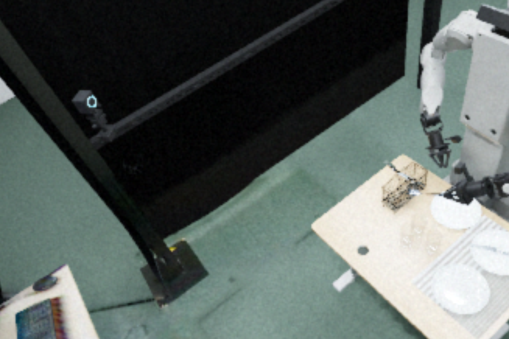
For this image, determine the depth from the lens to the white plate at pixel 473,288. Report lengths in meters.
The white plate at pixel 473,288 sits about 1.60 m away.
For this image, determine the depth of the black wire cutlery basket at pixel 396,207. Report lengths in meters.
The black wire cutlery basket at pixel 396,207 sits about 1.82 m away.
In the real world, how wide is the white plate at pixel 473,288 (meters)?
I'd estimate 0.20 m.
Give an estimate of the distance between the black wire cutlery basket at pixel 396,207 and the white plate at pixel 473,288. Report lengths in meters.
They're about 0.43 m apart.
